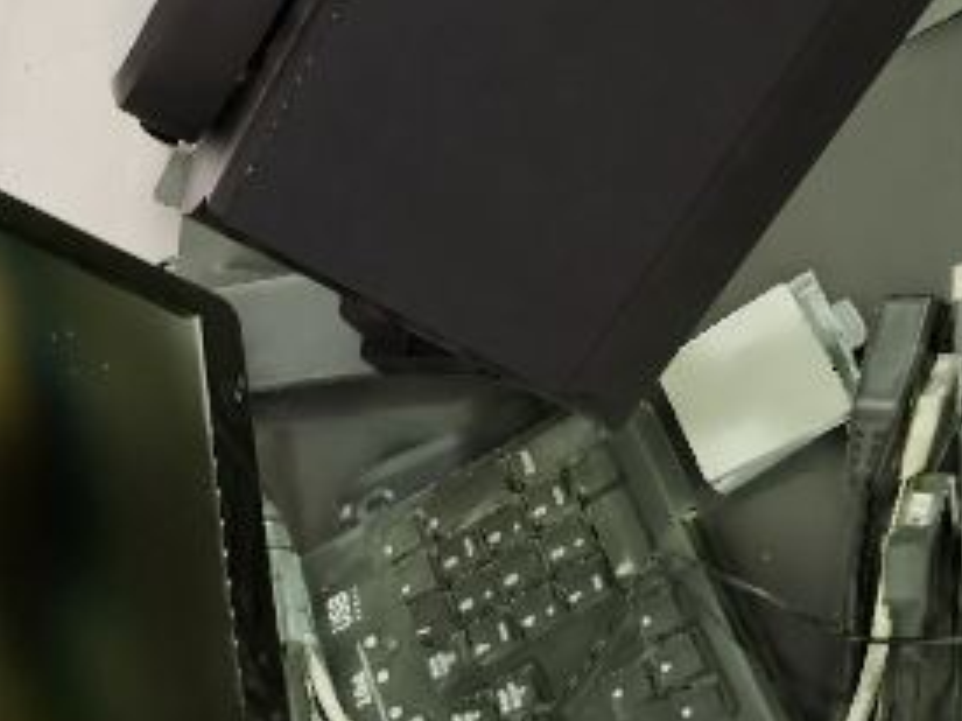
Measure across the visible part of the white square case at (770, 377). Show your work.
True size ≈ 7.1 cm
Edge pixels: (686, 430), (863, 320)
Size in pixels = √((863 - 686)² + (430 - 320)²) = 208 px
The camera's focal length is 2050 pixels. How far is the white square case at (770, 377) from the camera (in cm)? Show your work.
Distance from the camera = focal length × true size / size in pixels = 2050 × 7.1 / 208 = 70.0 cm
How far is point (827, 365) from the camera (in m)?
0.703
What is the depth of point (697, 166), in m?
0.307
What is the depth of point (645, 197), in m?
0.311
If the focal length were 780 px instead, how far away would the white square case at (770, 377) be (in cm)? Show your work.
Distance from the camera = focal length × true size / size in pixels = 780 × 7.1 / 208 = 26.6 cm
